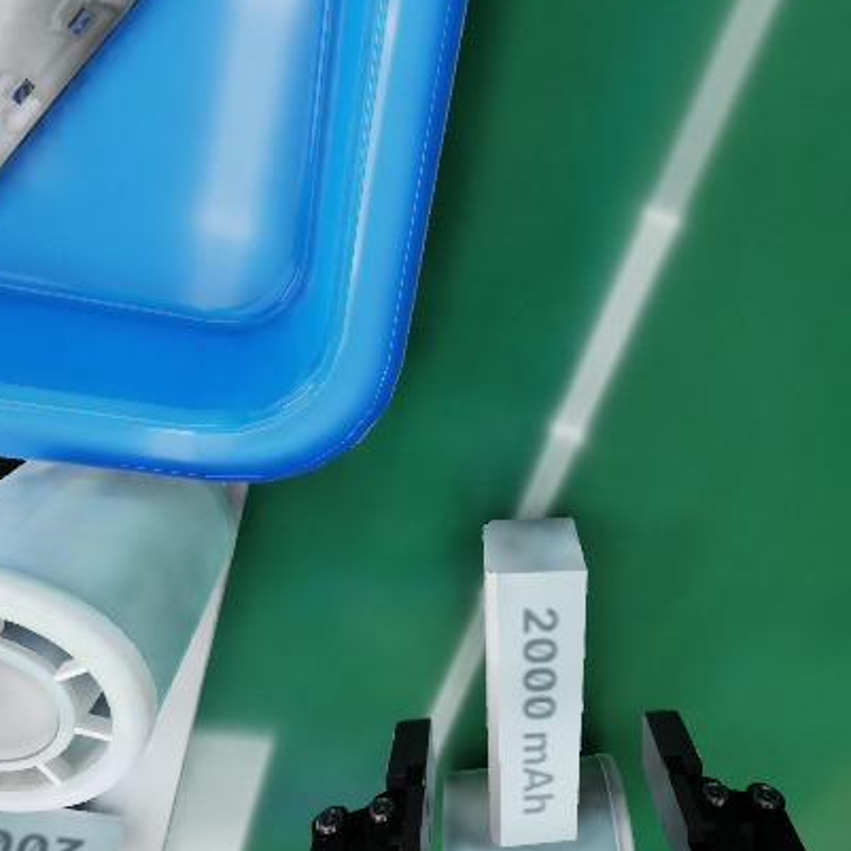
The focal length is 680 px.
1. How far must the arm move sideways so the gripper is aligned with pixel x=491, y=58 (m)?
left 0.010
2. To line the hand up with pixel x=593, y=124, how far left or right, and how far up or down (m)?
right 0.013 / up 0.145
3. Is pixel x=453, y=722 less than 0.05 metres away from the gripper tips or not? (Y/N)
N
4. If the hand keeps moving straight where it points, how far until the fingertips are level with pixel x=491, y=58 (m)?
0.012
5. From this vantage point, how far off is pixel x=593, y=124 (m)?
0.153
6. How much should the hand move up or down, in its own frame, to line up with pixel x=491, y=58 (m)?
up 0.157
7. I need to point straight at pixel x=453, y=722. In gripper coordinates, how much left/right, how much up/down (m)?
left 0.024 / down 0.045
